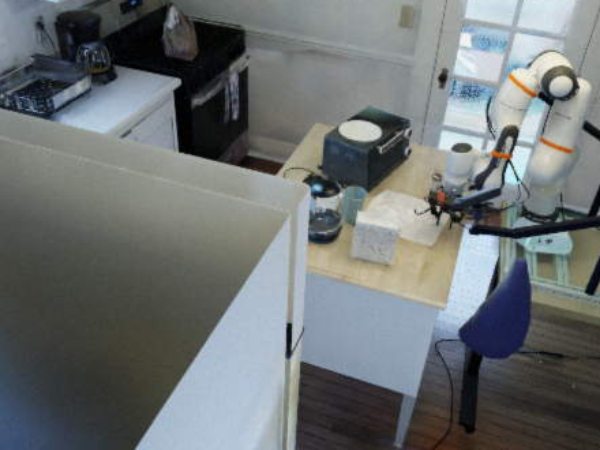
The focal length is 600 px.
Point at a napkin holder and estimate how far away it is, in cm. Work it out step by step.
Position in the image: (362, 237)
Endpoints: (351, 242), (396, 251)
Size in pixels = sqrt((396 - 351)**2 + (251 - 242)**2) = 46 px
Physical size ~ 15.6 cm
Distance = focal length * physical size / size in pixels = 600 * 15.6 / 46 = 203.5 cm
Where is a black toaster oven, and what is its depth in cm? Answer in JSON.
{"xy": [364, 158], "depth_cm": 234.0}
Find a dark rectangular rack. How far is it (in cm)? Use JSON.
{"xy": [75, 72], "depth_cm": 289.9}
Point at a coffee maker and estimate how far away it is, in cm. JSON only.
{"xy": [89, 32], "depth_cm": 295.5}
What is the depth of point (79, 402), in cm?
138.5
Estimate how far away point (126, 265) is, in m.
1.057
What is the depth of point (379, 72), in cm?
374.5
